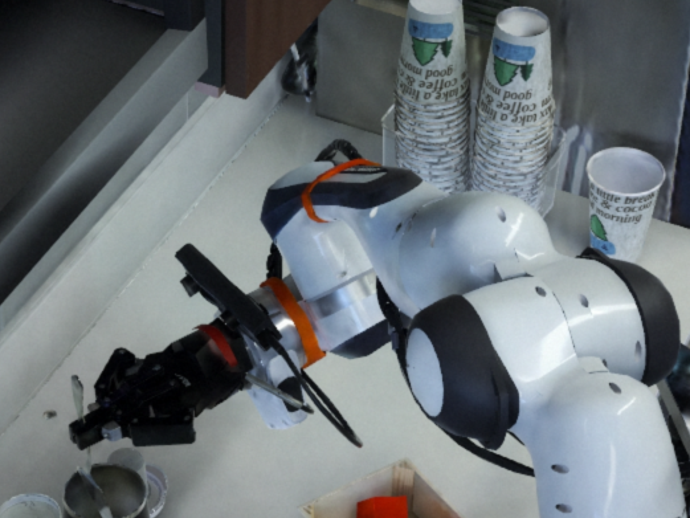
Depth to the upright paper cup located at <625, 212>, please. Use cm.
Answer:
267
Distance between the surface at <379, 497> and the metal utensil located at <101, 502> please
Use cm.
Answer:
29
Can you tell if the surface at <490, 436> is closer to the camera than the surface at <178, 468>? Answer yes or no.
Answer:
Yes
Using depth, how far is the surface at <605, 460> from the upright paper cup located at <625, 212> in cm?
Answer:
96
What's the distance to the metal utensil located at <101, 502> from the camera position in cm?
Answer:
224
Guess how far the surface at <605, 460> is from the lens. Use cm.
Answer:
174
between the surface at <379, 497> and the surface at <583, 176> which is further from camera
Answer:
surface at <583, 176>
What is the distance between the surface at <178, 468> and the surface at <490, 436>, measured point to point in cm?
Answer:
72
